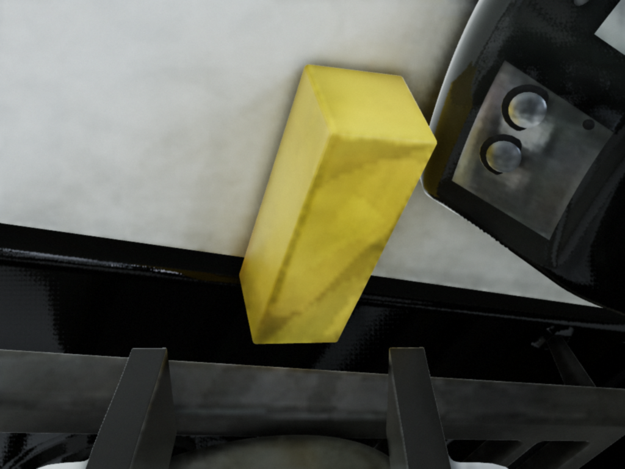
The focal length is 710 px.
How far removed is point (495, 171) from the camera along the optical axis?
0.169 m

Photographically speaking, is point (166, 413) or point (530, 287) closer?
point (166, 413)

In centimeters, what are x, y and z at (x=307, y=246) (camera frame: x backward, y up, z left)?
(-17.7, -0.3, 0.1)

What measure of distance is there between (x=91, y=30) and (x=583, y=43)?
4.05 inches

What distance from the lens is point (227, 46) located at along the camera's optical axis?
0.162m

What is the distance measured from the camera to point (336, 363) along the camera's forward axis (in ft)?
0.912

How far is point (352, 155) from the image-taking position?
0.518ft

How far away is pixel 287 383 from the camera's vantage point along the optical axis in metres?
0.212

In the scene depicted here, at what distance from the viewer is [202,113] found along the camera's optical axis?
174 millimetres

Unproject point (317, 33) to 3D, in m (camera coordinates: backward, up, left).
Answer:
(-0.165, 0.047, -0.001)

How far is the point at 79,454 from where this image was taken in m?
0.333

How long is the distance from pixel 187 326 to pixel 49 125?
94mm

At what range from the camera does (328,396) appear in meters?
0.218

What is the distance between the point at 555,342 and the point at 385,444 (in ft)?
0.291

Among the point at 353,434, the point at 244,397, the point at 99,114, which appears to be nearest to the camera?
the point at 99,114

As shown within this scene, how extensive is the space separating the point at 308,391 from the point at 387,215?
0.069m

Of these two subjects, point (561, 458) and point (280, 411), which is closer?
point (280, 411)
